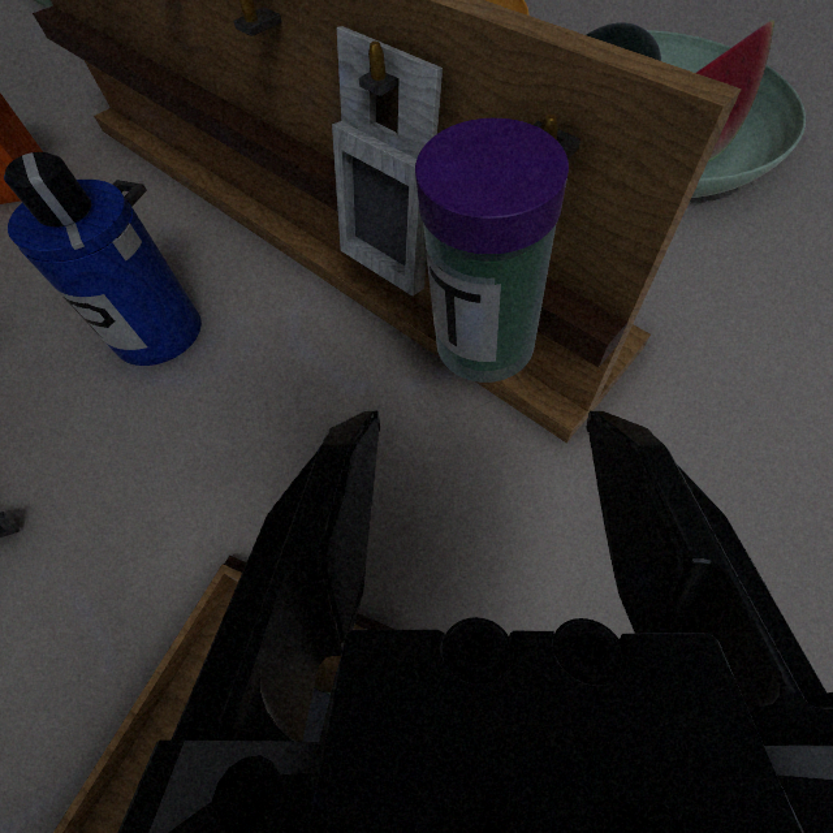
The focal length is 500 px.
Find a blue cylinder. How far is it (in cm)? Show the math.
Pixel: (47, 228)
Edge pixels: (34, 258), (75, 179)
Apparent size = √((75 - 34)² + (258 - 179)²) = 89 px
Actual size ≈ 3.7 cm
Depth = focal length · actual size / apparent size = 500 · 3.7 / 89 = 20.8 cm
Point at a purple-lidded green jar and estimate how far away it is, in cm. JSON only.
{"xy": [509, 197], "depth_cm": 12.2}
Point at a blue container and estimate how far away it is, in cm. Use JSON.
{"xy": [129, 279], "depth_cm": 22.9}
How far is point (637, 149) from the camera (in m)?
0.140
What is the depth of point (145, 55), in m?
0.289
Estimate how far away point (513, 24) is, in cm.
14.2
